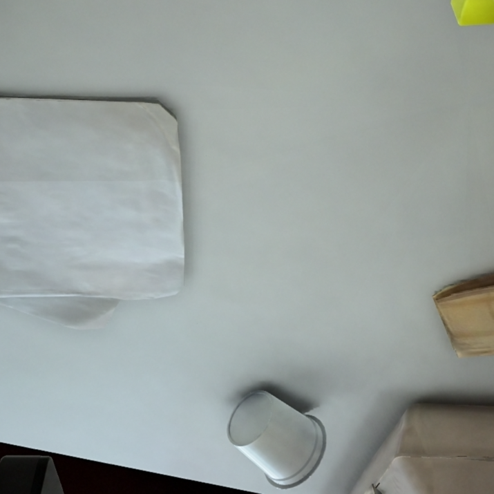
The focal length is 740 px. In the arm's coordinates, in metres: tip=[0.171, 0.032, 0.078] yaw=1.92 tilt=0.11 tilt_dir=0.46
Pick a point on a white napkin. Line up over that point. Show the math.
White napkin: pixel (101, 170)
Where the gripper would land: above the image
Error right in the image ~ -0.060 m
Error up in the image ~ -0.104 m
Image right, in the arm's axes = (cos(yaw), sin(yaw)) = (cos(1.92), sin(1.92)) = (-0.342, 0.940)
Image up, in the arm's axes = (-sin(yaw), cos(yaw)) = (-0.940, -0.342)
Move = error right * image right + error up * image up = -0.060 * (-0.342, 0.940) + (-0.104) * (-0.940, -0.342) = (0.118, -0.021) m
Goal = tip + move = (0.171, 0.032) + (0.118, -0.021) = (0.289, 0.011) m
Distance to move = sqrt(0.118**2 + (-0.021)**2) = 0.120 m
Lined up before moving (within 0.02 m)? 0.120 >= 0.02, so no
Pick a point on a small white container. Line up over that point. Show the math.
Small white container: pixel (287, 456)
Where the gripper would land: above the image
Error right in the image ~ 0.026 m
Error up in the image ~ -0.309 m
Image right, in the arm's axes = (cos(yaw), sin(yaw)) = (cos(1.92), sin(1.92)) = (-0.342, 0.940)
Image up, in the arm's axes = (-sin(yaw), cos(yaw)) = (-0.940, -0.342)
Move = error right * image right + error up * image up = 0.026 * (-0.342, 0.940) + (-0.309) * (-0.940, -0.342) = (0.282, 0.130) m
Goal = tip + move = (0.171, 0.032) + (0.282, 0.130) = (0.453, 0.162) m
Distance to move = sqrt(0.282**2 + 0.130**2) = 0.311 m
Lined up before moving (within 0.02 m)? 0.311 >= 0.02, so no
